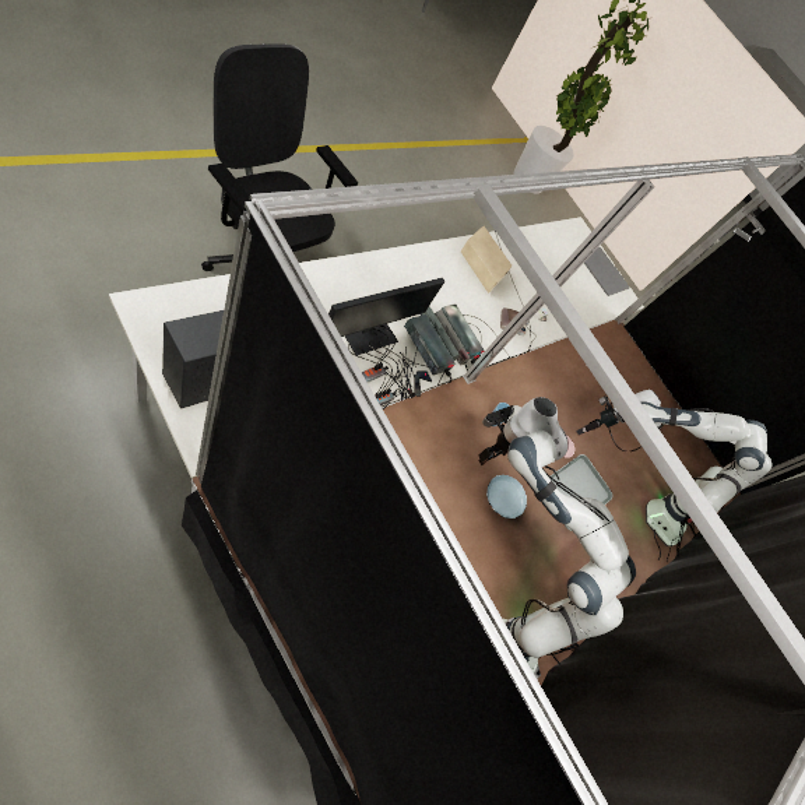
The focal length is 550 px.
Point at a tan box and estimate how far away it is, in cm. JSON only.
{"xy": [482, 259], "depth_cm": 280.3}
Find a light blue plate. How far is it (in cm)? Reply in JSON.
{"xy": [513, 499], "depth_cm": 230.8}
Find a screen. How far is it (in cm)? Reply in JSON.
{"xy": [399, 302], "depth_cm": 221.8}
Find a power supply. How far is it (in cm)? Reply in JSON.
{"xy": [467, 337], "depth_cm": 255.3}
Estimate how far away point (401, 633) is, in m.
0.953
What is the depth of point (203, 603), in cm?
226.0
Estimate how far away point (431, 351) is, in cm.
241.4
